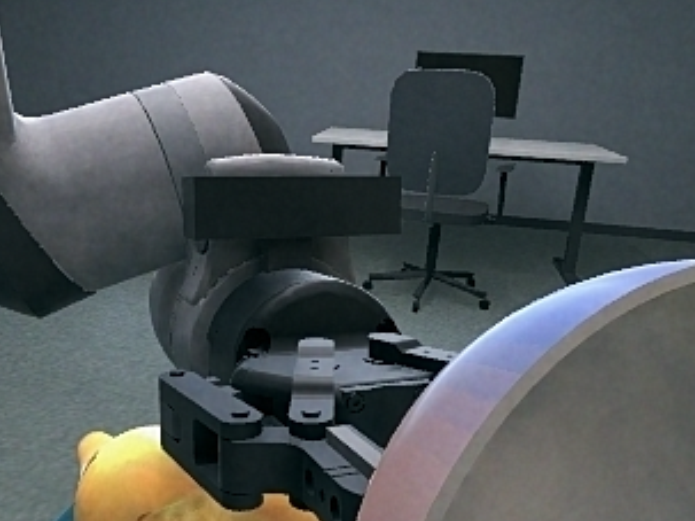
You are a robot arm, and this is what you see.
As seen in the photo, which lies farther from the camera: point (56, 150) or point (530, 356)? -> Point (56, 150) is deeper.
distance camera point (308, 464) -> It's about 16.8 cm away.
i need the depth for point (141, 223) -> About 33.1 cm.
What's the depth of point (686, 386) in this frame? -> 15.7 cm, roughly.
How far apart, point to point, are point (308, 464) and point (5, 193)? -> The distance is about 21.4 cm.
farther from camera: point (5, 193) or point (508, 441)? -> It would be point (5, 193).
